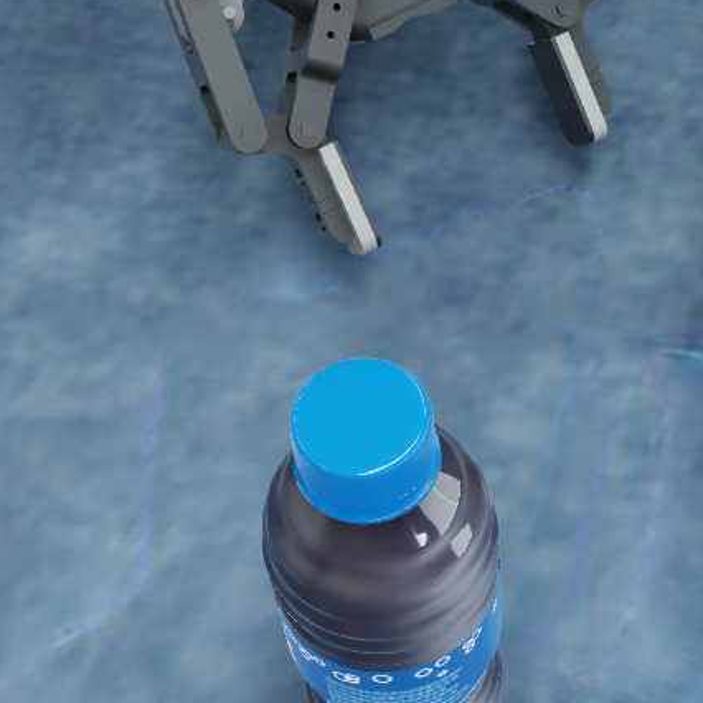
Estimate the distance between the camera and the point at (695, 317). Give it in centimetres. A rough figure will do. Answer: ~58 cm.
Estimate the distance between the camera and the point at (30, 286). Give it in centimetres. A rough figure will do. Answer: ~61 cm.
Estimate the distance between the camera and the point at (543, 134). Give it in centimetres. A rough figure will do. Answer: ~63 cm.
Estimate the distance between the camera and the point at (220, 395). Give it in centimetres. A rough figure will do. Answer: ~58 cm.
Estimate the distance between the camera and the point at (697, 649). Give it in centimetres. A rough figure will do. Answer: ~51 cm.
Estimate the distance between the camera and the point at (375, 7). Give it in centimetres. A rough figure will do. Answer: ~56 cm.
